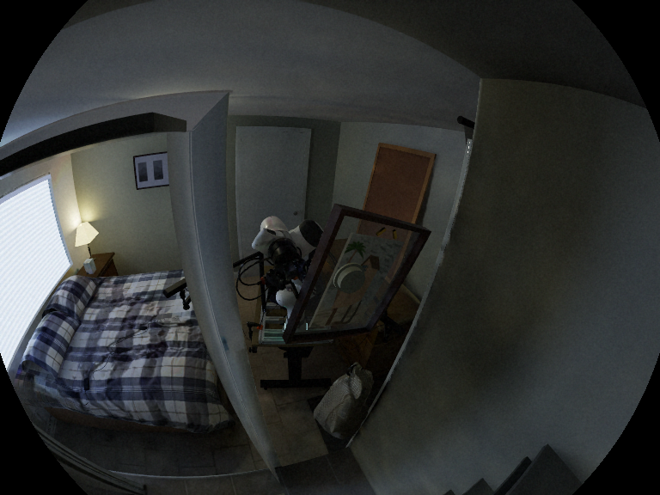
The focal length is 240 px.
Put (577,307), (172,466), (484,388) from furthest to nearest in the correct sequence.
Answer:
(172,466)
(484,388)
(577,307)

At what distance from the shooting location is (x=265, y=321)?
5.309ft

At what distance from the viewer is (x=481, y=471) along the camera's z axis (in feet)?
1.09

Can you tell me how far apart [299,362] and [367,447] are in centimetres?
86.5

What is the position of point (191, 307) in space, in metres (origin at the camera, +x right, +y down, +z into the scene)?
(-1.132, 0.487, 1.680)

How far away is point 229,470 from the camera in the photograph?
1.09 metres

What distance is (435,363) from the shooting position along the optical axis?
546 mm

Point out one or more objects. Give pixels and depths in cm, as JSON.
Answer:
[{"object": "checked cloth", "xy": [343, 423], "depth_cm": 84.8}]

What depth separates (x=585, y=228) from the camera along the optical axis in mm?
212

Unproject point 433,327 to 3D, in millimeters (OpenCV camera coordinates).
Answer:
(269, 209, 556)

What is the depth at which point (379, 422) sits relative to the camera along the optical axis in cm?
81.7

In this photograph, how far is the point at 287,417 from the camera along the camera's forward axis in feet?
5.30

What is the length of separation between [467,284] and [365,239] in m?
0.25

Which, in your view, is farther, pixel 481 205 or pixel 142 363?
pixel 142 363

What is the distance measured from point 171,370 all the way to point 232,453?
836 mm

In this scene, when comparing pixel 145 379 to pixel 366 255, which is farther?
pixel 145 379

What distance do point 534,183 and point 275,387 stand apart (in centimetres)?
215.8

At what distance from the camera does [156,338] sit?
4.321ft
